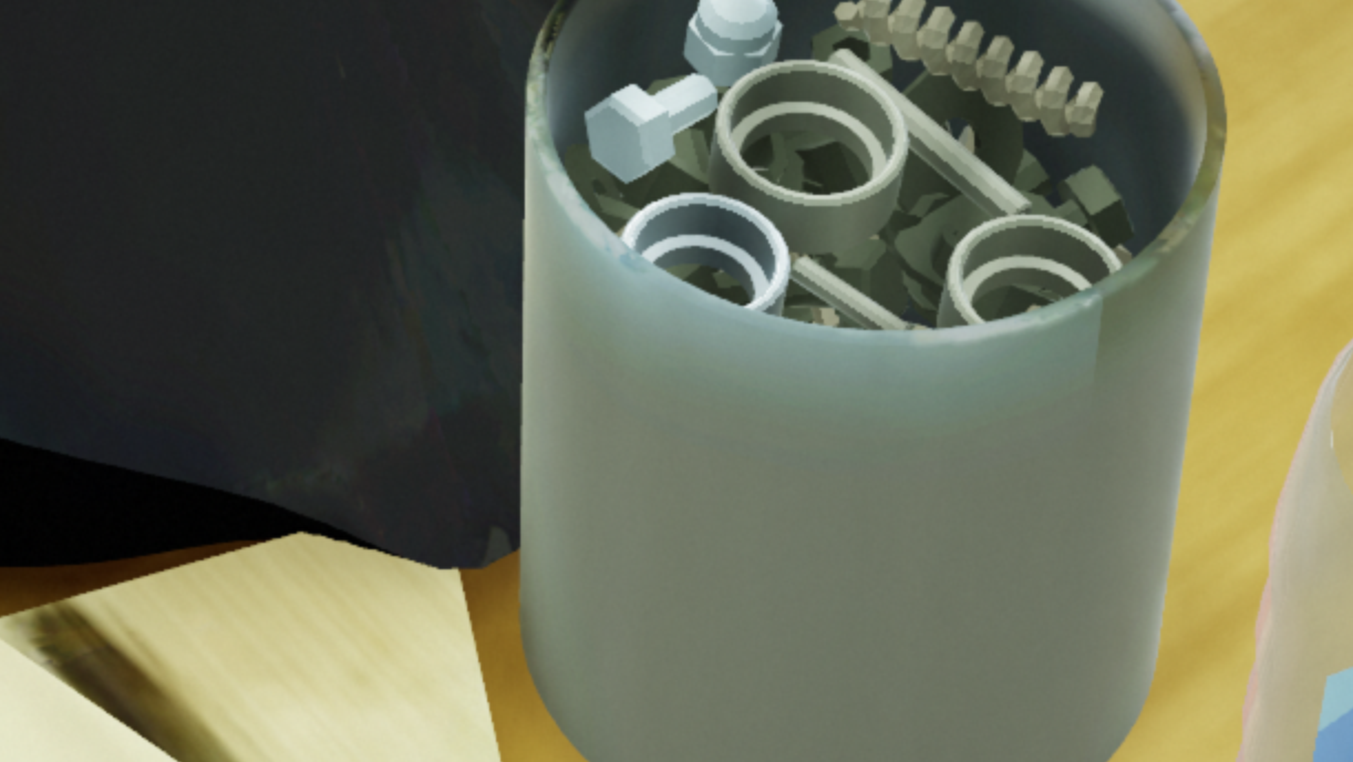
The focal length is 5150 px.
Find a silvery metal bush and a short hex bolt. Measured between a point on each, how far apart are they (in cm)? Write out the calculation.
Silvery metal bush: at (678, 231), depth: about 78.3 cm
Short hex bolt: at (627, 127), depth: about 78.8 cm
Gap across the image: about 1.8 cm
Depth gap = 78.8 - 78.3 = 0.5 cm
Total distance = sqrt(gap across the image^2 + depth gap^2) = sqrt(1.8^2 + 0.5^2) = 1.9 cm
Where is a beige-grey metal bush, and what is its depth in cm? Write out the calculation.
Position in the image: (740, 111)
Opposite edges: (713, 138), (902, 176)
Apparent size = sqrt((902 - 713)^2 + (176 - 138)^2) = 193 px
Real size: about 3.0 cm
Depth = focal length * real size / apparent size = 5150 * 3.0 / 193 = 80.1 cm
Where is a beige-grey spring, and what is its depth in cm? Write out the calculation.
Position in the image: (1055, 111)
Opposite edges: (861, 0), (1095, 120)
Apparent size = sqrt((1095 - 861)^2 + (120 - 0)^2) = 263 px
Real size: about 4.2 cm
Depth = focal length * real size / apparent size = 5150 * 4.2 / 263 = 82.2 cm
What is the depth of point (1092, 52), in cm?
81.8
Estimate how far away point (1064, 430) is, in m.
0.77
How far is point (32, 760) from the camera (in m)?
0.80
